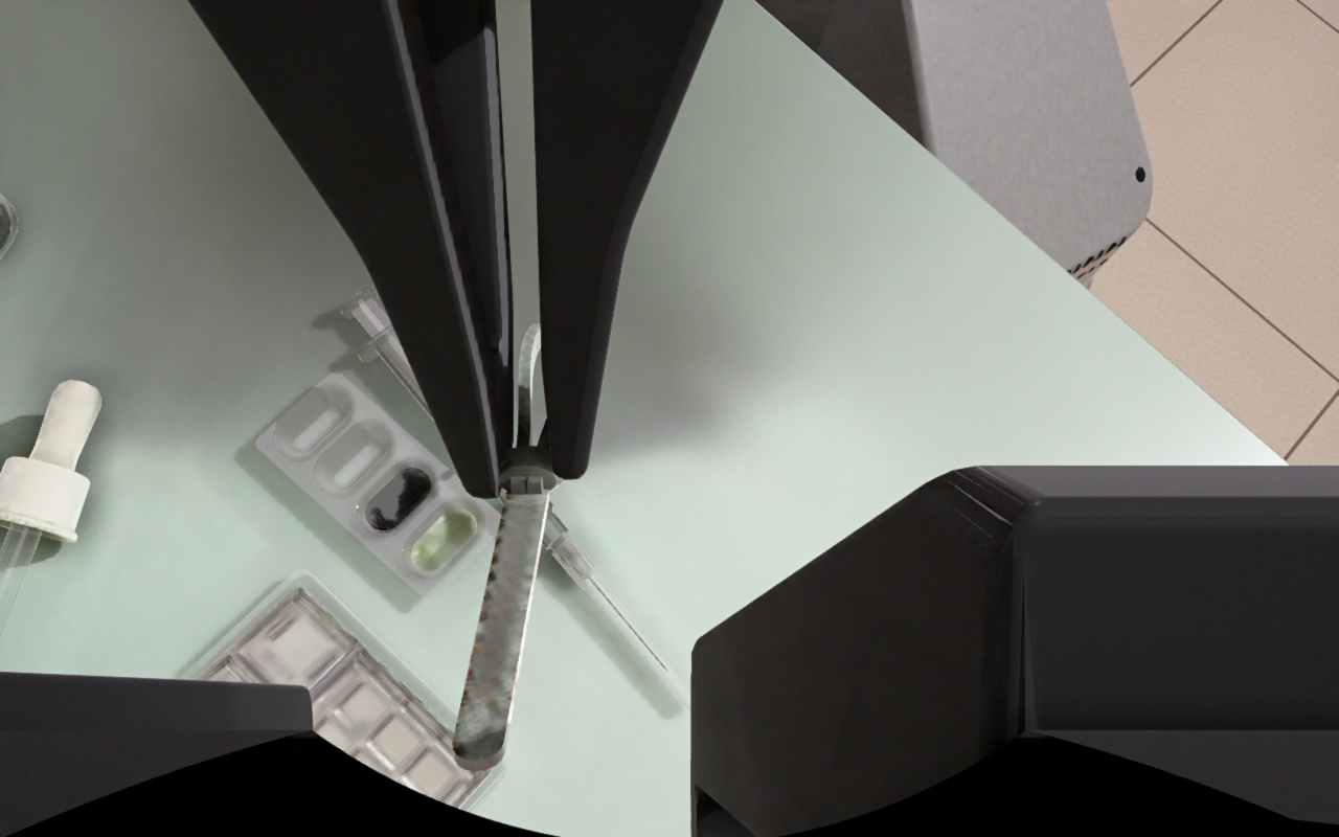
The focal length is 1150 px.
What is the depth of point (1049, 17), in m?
0.819
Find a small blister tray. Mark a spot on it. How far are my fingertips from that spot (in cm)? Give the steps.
Where the fingertips would meet: at (504, 748), depth: about 9.5 cm
Small blister tray: at (314, 450), depth: about 31.5 cm
Forward = object depth - fingertip depth = 31.5 - 9.5 = 22.0 cm
Right of the fingertips: about -8.4 cm
Down from the fingertips: about -1.8 cm
Distance = sqrt(forward^2 + right^2 + down^2) = sqrt(22.0^2 + (-8.4)^2 + (-1.8)^2) = 23.6 cm
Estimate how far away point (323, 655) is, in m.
0.300
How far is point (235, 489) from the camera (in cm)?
31.4
